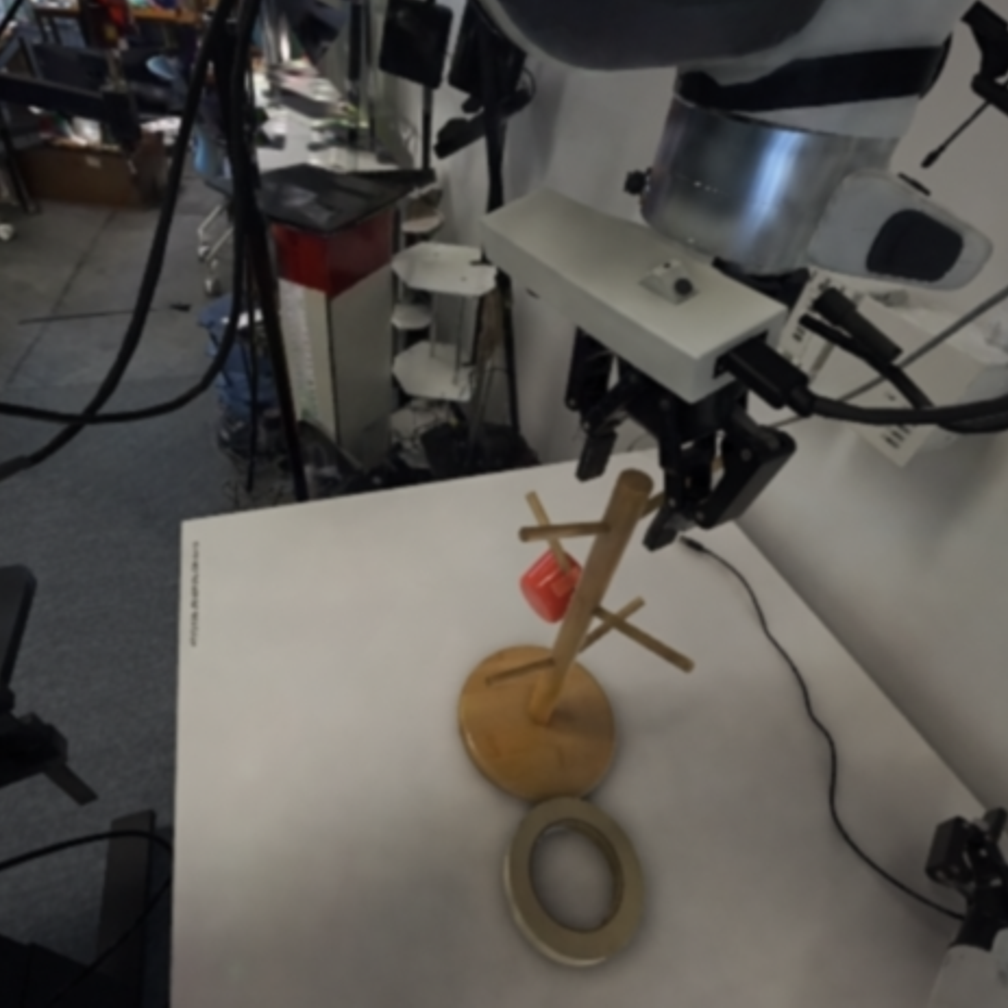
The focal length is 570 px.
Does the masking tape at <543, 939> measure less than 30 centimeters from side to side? Yes
